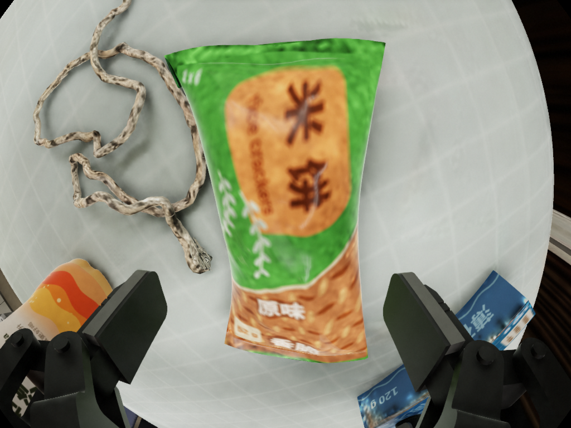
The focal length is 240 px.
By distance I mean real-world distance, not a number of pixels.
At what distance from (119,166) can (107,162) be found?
0.011m

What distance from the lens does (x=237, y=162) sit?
89 millimetres

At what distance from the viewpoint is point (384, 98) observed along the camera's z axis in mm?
114

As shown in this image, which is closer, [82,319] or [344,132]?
[344,132]

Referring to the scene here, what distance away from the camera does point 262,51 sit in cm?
8.8

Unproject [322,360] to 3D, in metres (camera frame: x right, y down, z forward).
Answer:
(0.025, 0.098, 0.138)

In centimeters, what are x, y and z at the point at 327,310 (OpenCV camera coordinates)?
(2.1, 4.7, 10.9)

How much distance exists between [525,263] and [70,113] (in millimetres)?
431

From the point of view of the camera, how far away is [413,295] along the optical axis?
6.1cm

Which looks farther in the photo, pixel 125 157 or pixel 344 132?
pixel 125 157

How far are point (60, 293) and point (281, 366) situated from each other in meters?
0.195

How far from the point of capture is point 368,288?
0.158 m

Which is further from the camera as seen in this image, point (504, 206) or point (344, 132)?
point (504, 206)

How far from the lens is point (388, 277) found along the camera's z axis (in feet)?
0.506

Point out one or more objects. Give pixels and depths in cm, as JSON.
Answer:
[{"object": "tangled beige rope", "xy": [196, 259], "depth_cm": 14.3}, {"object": "snack bag", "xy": [302, 259], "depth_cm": 9.8}]

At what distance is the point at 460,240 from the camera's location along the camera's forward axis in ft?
0.476

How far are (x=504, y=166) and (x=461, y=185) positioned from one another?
1.90 inches

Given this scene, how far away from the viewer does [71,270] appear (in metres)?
0.127
